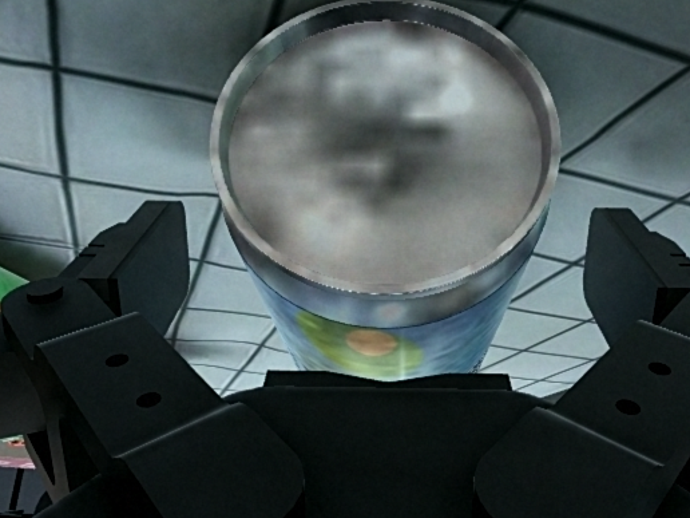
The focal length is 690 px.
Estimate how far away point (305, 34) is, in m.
0.114
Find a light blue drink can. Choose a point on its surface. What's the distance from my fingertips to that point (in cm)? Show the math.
Where the fingertips would meet: pixel (387, 233), depth: about 15.4 cm
Light blue drink can: pixel (395, 180), depth: about 10.2 cm
Forward = object depth - fingertip depth = 10.2 - 15.4 = -5.2 cm
Right of the fingertips: about 0.1 cm
Down from the fingertips: about -1.3 cm
Distance = sqrt(forward^2 + right^2 + down^2) = sqrt((-5.2)^2 + 0.1^2 + (-1.3)^2) = 5.4 cm
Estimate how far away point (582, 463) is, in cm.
6.1
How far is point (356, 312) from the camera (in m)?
0.096
